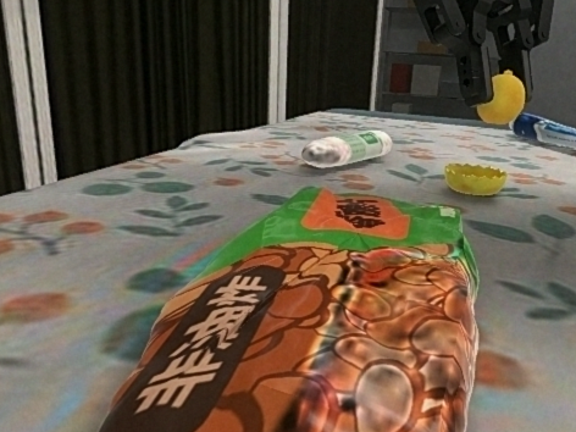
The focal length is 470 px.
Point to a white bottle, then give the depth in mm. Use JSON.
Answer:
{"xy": [361, 149], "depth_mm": 426}

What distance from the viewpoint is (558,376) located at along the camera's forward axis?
0.466 feet

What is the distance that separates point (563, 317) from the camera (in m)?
0.18

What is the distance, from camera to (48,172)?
2.539 feet

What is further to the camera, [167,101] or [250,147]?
[167,101]

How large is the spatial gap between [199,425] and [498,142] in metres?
0.65

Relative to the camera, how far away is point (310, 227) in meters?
0.18

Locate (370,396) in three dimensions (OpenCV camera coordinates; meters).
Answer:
(0.019, 0.039, 0.101)

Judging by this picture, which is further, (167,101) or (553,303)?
(167,101)

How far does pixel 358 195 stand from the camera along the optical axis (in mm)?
246

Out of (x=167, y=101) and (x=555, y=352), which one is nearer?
(x=555, y=352)

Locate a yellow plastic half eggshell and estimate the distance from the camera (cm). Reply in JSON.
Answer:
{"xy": [494, 181], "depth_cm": 32.8}

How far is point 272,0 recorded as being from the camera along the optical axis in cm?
102.5

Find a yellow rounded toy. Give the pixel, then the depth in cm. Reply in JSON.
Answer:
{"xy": [491, 112], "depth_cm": 31.4}

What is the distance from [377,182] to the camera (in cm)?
38.2

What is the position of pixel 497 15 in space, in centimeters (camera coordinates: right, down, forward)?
(16.5, -15.7, 34.2)

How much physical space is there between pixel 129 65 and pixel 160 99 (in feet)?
0.27

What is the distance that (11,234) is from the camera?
25.2 cm

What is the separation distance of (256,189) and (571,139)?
1.509ft

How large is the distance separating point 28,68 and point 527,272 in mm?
737
